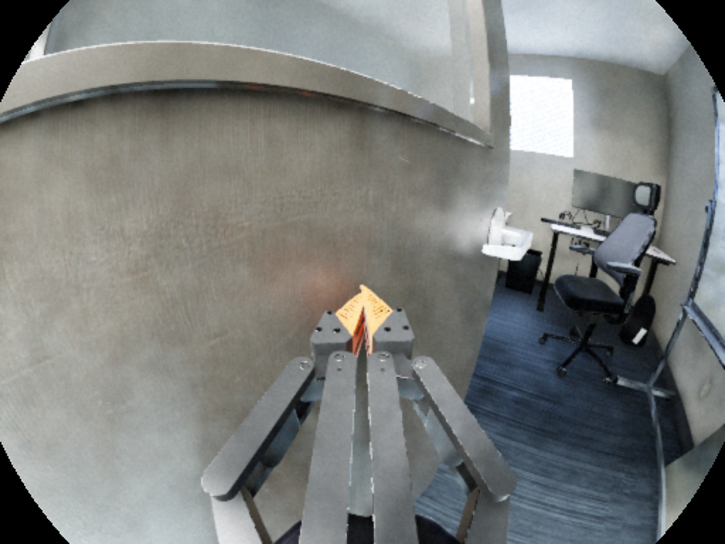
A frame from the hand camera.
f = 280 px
1. What is the Euclidean distance between the spot at (179, 235) and the chair located at (630, 237)?
(A) 133.9 centimetres
(B) 203.1 centimetres
(C) 307.9 centimetres
(B) 203.1 centimetres
2. What's the distance to the spot at (620, 427) from the camera position?
(A) 421.3 centimetres
(B) 248.6 centimetres
(C) 86.6 centimetres
(D) 146.7 centimetres
(C) 86.6 centimetres
3. distance from camera to the chair located at (630, 237)?
(A) 183.0 centimetres
(B) 112.2 centimetres
(C) 486.8 centimetres
(D) 298.4 centimetres
(B) 112.2 centimetres
4. Checking: how far is the spot at (240, 376) from my camera right now?
(A) 8.6 centimetres
(B) 14.3 centimetres
(B) 14.3 centimetres
5. Determine whether the spot at (122, 420) is located at a distance greater than 20 centimetres from the camera.
(A) No
(B) Yes
(A) No
